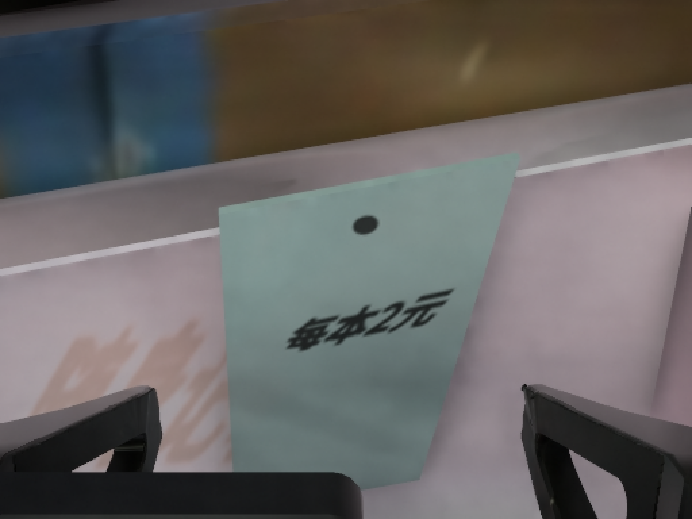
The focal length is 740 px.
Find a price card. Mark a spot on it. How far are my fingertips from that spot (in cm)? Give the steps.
Where the fingertips would meet: at (341, 408), depth: about 17.5 cm
Price card: at (360, 357), depth: about 19.1 cm
Forward = object depth - fingertip depth = 19.1 - 17.5 = 1.6 cm
Right of the fingertips: about 0.5 cm
Down from the fingertips: about -1.0 cm
Total distance = sqrt(forward^2 + right^2 + down^2) = sqrt(1.6^2 + 0.5^2 + (-1.0)^2) = 2.0 cm
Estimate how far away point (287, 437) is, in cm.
21.4
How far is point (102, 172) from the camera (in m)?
0.20
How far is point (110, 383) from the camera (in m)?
0.23
